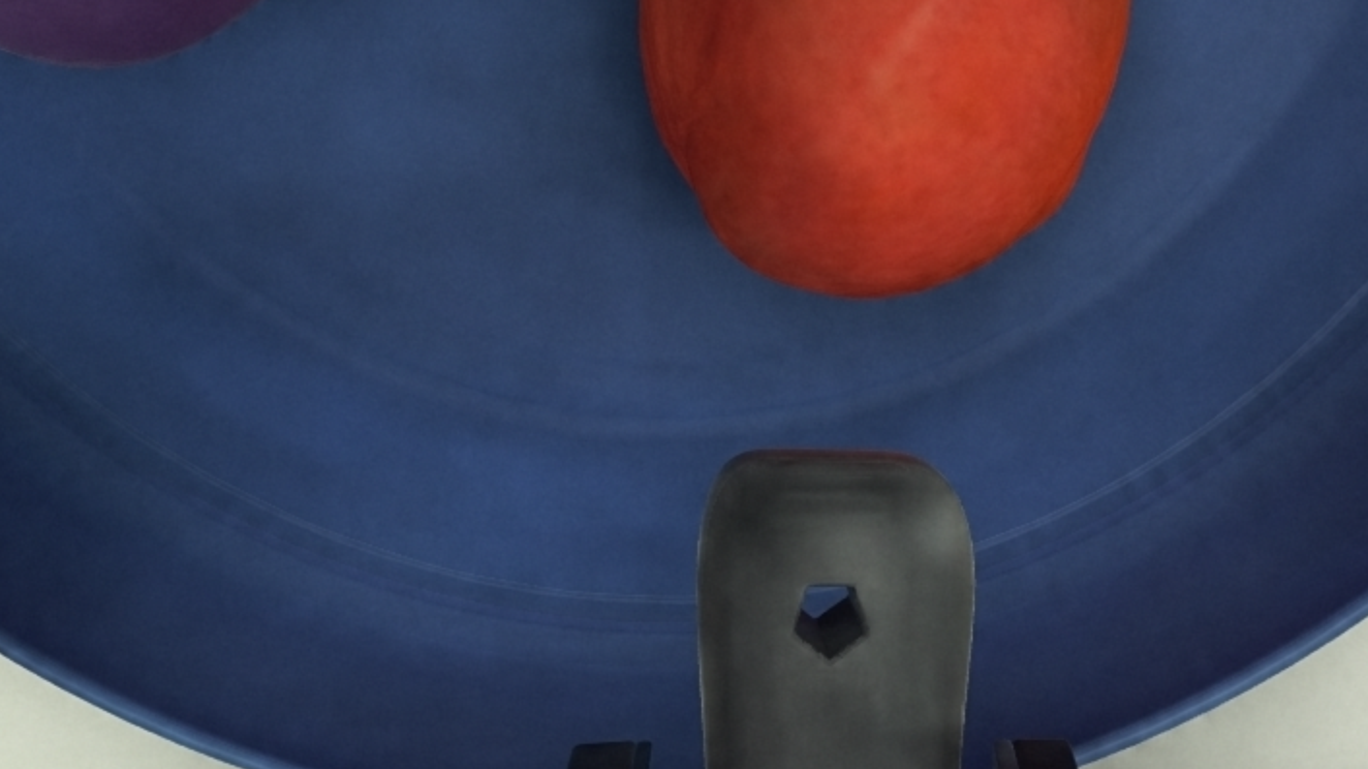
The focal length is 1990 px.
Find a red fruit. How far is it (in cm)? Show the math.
Position in the image: (917, 128)
Endpoints: (639, 40), (1125, 40)
Size in the image = 1125 − 639 = 486 px
Actual size ≈ 4.8 cm
Distance from the camera = focal length × actual size ÷ size in the image = 1990 × 4.8 ÷ 486 = 19.7 cm
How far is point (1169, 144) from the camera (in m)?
0.232
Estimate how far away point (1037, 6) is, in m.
0.184
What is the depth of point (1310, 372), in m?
0.235
